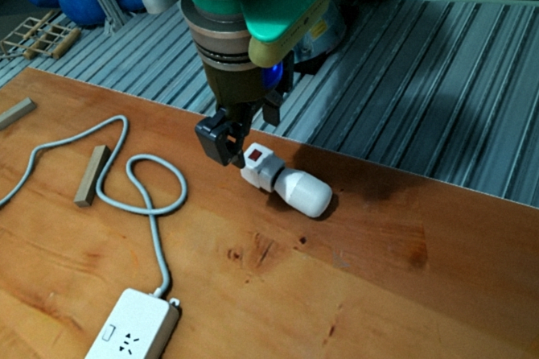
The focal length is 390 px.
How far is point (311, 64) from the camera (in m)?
0.70
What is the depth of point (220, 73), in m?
0.34
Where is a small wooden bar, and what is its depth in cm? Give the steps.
Location: (94, 163)
Opposite edges: (80, 207), (105, 144)
Apparent size = √((105 − 80)² + (207 − 144)²) = 68 px
Real size ≈ 12.3 cm
Depth = focal length × real size / apparent size = 390 × 12.3 / 68 = 70.5 cm
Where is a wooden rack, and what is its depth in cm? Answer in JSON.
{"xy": [63, 43], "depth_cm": 103.1}
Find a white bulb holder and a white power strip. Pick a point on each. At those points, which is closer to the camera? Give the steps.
White bulb holder: at (256, 173), depth ≈ 51.4 cm
White power strip: at (141, 333), depth ≈ 45.3 cm
Comparison: 45.3 < 51.4
Closer: white power strip
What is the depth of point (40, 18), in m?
1.77
